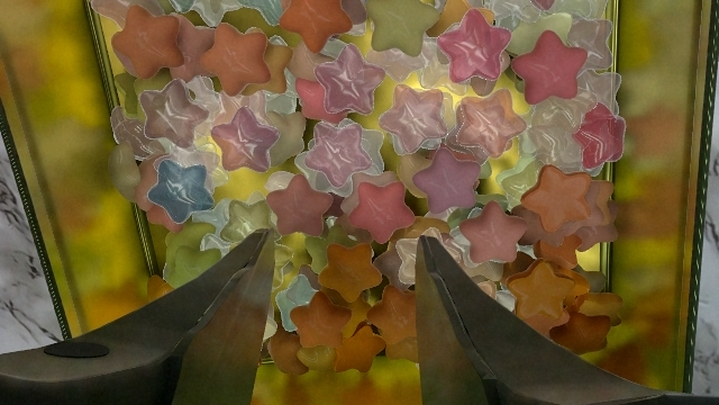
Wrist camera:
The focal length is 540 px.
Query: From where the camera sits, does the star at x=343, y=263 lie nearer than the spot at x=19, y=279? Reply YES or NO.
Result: YES.
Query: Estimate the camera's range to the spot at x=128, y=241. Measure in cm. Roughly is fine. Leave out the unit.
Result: 19
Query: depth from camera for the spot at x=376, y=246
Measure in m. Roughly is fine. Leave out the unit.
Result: 0.19
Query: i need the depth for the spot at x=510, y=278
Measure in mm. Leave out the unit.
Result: 166
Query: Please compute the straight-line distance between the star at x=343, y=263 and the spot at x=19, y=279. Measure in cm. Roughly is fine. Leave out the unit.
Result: 13
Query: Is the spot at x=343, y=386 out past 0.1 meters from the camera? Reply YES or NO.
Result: YES.
